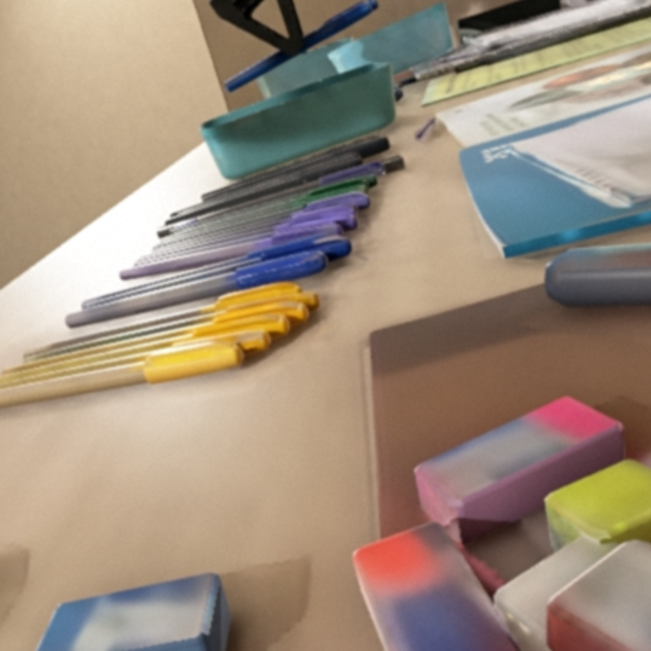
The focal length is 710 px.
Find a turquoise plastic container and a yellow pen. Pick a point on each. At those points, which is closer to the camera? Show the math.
Turquoise plastic container: at (295, 116), depth ≈ 59.9 cm
Yellow pen: at (197, 362), depth ≈ 24.8 cm
Depths: 24.8 < 59.9
Answer: yellow pen
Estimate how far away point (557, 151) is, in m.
0.343
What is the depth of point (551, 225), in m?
0.261
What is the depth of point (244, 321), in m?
0.258
